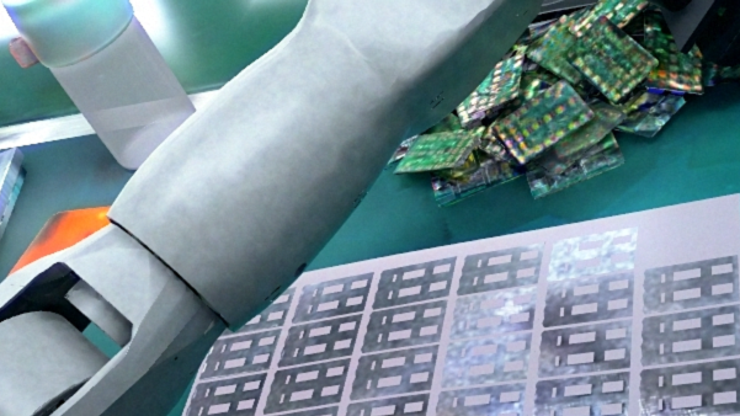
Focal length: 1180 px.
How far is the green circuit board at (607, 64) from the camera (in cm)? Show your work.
Real size ~ 4.0 cm
Edges: (591, 82), (631, 38)
Size in the image = sqrt((631 - 591)**2 + (82 - 38)**2) = 59 px
Depth = focal length * real size / size in the image = 1180 * 4.0 / 59 = 80.0 cm
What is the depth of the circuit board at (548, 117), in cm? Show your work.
Real size ~ 6.4 cm
Edges: (503, 148), (579, 97)
Size in the image = sqrt((579 - 503)**2 + (148 - 97)**2) = 92 px
Depth = focal length * real size / size in the image = 1180 * 6.4 / 92 = 82.1 cm
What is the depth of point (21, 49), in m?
0.975
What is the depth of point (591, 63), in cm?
82.1
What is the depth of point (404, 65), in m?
0.650
